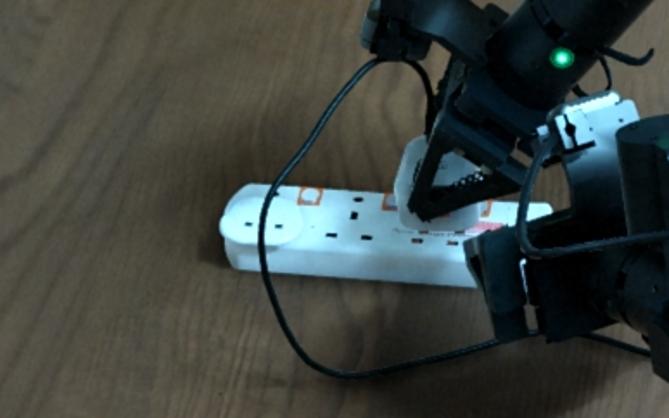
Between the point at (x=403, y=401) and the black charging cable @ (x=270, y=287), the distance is 0.1 metres.
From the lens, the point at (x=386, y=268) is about 2.2 metres away.
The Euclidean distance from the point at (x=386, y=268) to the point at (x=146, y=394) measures 0.2 metres.
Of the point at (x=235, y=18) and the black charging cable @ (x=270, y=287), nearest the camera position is the black charging cable @ (x=270, y=287).
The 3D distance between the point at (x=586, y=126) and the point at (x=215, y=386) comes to 0.3 metres.
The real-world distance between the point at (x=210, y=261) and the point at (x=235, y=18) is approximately 0.3 metres.
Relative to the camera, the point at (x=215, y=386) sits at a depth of 2.2 metres.
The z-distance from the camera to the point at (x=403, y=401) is 2.1 metres.
